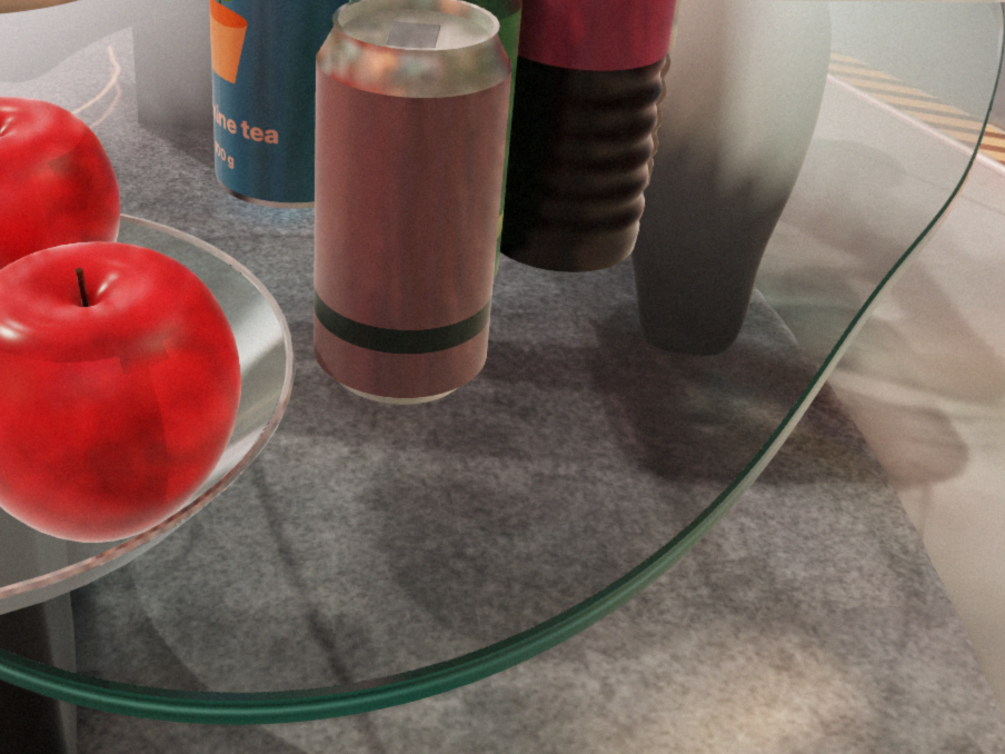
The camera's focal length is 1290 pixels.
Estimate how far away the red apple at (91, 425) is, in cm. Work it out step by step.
True size ≈ 7.7 cm
Edge pixels: (91, 242), (91, 542)
Size in the image = 542 - 242 = 300 px
Depth = focal length × true size / size in the image = 1290 × 7.7 / 300 = 33.1 cm
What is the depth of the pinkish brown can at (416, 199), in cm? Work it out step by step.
True size ≈ 5.6 cm
Edge pixels: (314, 198), (500, 200)
Size in the image = √((500 - 314)² + (200 - 198)²) = 186 px
Depth = focal length × true size / size in the image = 1290 × 5.6 / 186 = 38.8 cm
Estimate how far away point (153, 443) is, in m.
0.312
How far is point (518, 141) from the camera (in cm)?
46.8
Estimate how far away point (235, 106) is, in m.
0.512
